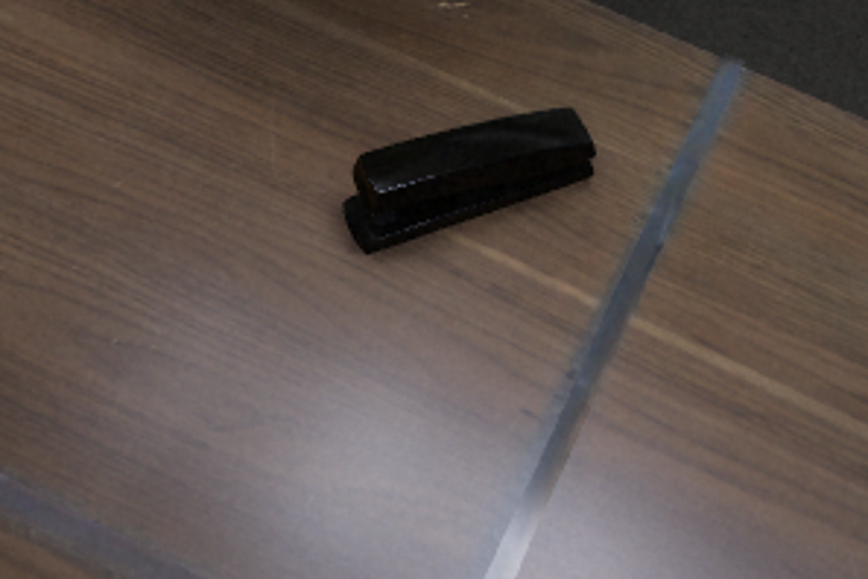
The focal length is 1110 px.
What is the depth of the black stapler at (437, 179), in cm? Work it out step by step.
True size ~ 15.3 cm
Opposite edges: (345, 210), (587, 130)
Apparent size = sqrt((587 - 345)**2 + (210 - 130)**2) = 255 px
Depth = focal length * true size / apparent size = 1110 * 15.3 / 255 = 66.6 cm
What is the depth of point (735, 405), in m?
0.638
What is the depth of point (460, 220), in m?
0.674
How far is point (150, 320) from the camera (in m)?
0.623
